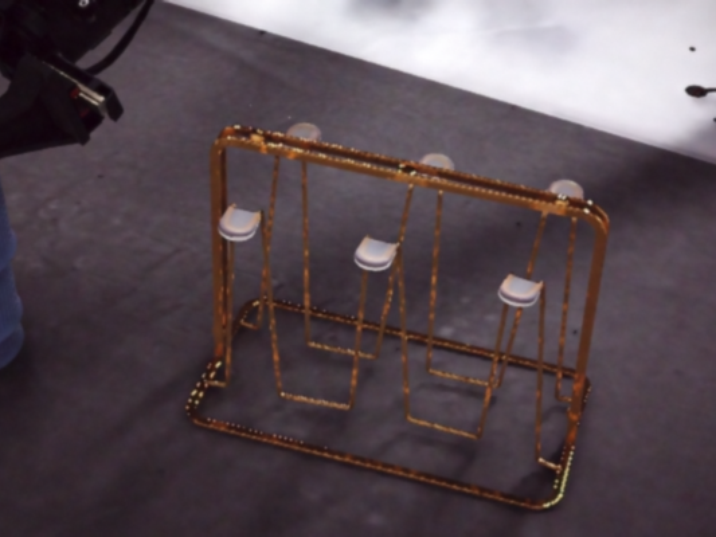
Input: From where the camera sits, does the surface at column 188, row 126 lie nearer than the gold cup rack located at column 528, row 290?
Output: nope
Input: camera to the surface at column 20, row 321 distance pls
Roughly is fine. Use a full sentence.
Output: The depth of the surface at column 20, row 321 is 119 cm.
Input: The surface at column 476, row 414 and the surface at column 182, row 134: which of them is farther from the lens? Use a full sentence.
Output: Given the surface at column 476, row 414 and the surface at column 182, row 134, the farther one from the lens is the surface at column 182, row 134.
